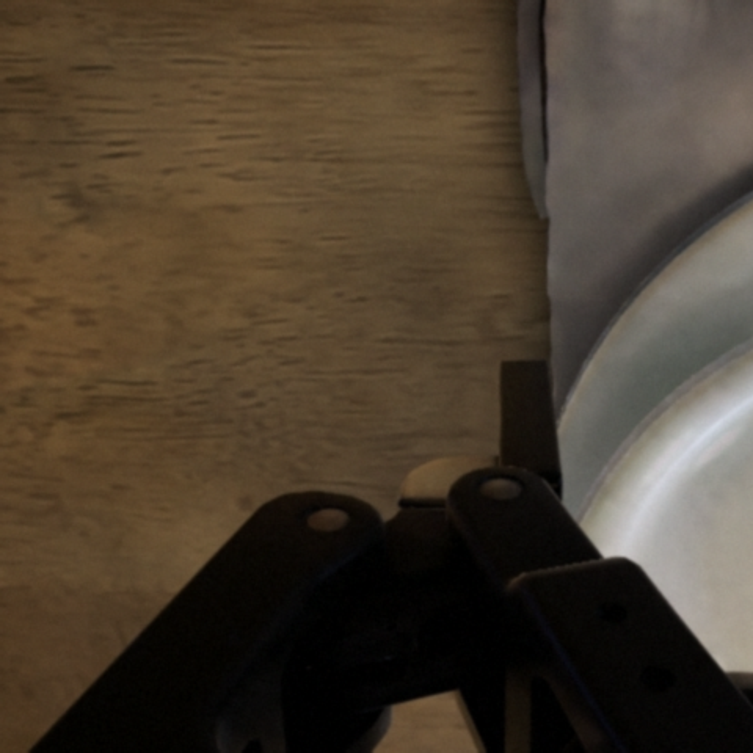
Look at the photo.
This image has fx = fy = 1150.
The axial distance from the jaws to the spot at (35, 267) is 7.1 cm.
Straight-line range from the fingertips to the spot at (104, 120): 13.1 cm.
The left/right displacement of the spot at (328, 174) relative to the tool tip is 6.3 cm to the left.
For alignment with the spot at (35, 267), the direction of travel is left.
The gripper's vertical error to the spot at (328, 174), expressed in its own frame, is 1.9 cm up.
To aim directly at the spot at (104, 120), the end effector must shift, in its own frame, up.
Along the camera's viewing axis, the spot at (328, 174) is 22.9 cm out.
